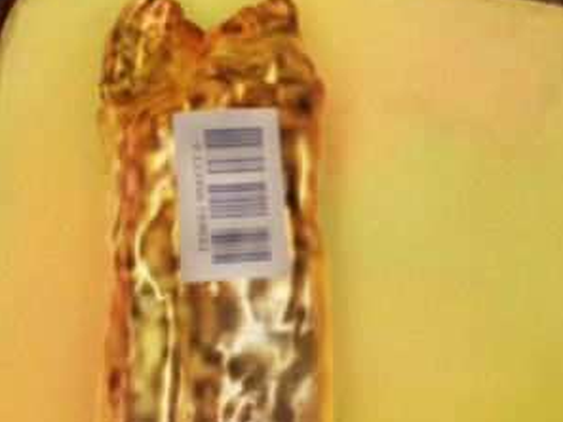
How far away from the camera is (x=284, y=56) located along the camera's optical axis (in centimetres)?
19.9

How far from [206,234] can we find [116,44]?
63 mm

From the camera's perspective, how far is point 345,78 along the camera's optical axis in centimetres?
23.5

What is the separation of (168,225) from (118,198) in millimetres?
16

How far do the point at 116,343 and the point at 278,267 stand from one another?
41 millimetres

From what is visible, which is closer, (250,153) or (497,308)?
(250,153)

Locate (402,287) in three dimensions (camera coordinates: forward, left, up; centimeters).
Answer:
(23.0, -3.3, -2.1)

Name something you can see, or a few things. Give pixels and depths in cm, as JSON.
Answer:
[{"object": "gold snack package", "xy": [204, 284], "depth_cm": 18.5}]

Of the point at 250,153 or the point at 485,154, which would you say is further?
the point at 485,154

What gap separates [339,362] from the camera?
228 millimetres

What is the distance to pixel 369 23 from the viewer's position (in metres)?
0.237

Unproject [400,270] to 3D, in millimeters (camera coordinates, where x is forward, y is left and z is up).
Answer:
(231, -33, -16)

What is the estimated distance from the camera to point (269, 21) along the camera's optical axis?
0.724 ft

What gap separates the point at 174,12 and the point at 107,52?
2.3cm

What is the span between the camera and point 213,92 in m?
0.188

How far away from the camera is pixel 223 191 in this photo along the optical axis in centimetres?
18.7

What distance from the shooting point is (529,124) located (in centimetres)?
23.7
